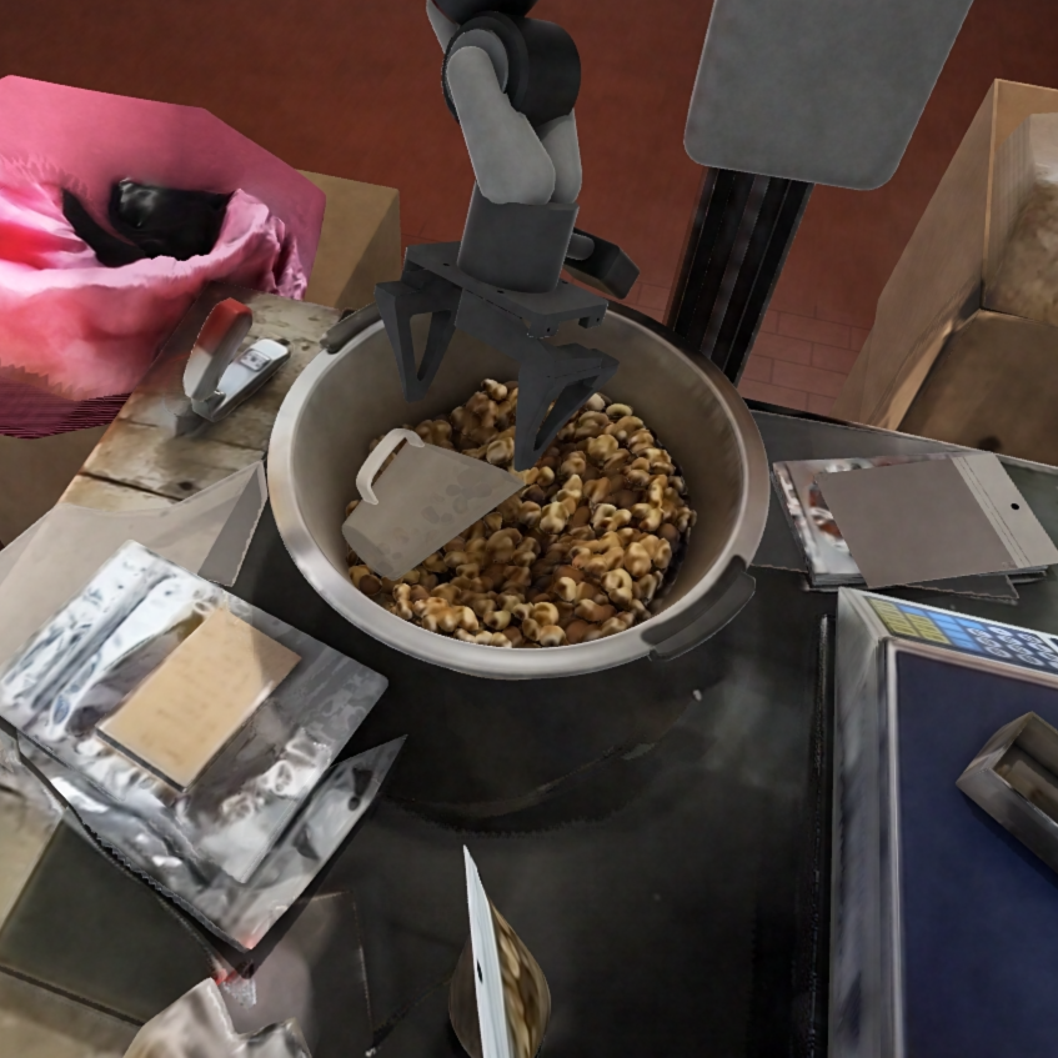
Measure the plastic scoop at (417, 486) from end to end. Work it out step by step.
True size: about 9.2 cm
Edges: (346, 540), (462, 454)
Size in pixels = sqrt((462 - 346)^2 + (540 - 454)^2) = 144 px
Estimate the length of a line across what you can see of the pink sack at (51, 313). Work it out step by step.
True size: about 34.2 cm
Edges: (29, 439), (91, 91)
Size in pixels = sqrt((91 - 29)^2 + (439 - 91)^2) = 353 px
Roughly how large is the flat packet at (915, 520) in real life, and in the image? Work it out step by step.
True size: about 14.9 cm
Edges: (839, 531), (1029, 506)
Size in pixels = sqrt((1029 - 839)^2 + (531 - 506)^2) = 192 px
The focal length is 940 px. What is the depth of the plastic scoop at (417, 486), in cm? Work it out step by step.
Distance = focal length * true size / size in pixels = 940 * 9.2 / 144 = 60.1 cm
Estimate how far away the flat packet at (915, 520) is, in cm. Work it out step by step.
Distance = focal length * true size / size in pixels = 940 * 14.9 / 192 = 72.9 cm
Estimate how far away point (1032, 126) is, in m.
1.04
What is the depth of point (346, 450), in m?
0.65
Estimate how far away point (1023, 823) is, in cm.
43.7
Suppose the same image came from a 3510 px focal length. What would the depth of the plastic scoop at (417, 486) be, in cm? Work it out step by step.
Distance = focal length * true size / size in pixels = 3510 * 9.2 / 144 = 224.2 cm
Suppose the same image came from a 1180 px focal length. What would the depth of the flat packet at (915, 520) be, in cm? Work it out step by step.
Distance = focal length * true size / size in pixels = 1180 * 14.9 / 192 = 91.6 cm
